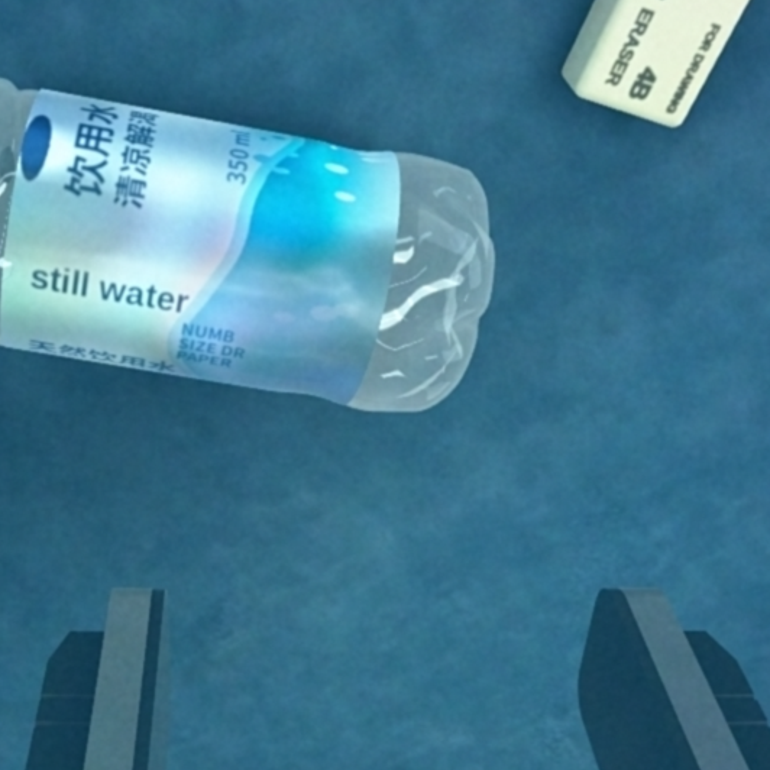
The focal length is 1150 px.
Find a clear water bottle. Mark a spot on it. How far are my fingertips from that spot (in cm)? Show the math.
Where the fingertips would meet: at (381, 654), depth ≈ 14.8 cm
Clear water bottle: at (329, 265), depth ≈ 23.1 cm
Forward = object depth − fingertip depth = 23.1 − 14.8 = 8.3 cm
Right of the fingertips ≈ 0.0 cm
Down from the fingertips ≈ -6.2 cm
Total distance = √(forward² + right² + down²) = √(8.3² + 0.0² + (-6.2)²) = 10.4 cm
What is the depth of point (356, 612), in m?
0.356
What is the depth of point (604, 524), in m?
0.336
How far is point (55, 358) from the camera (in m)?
0.305
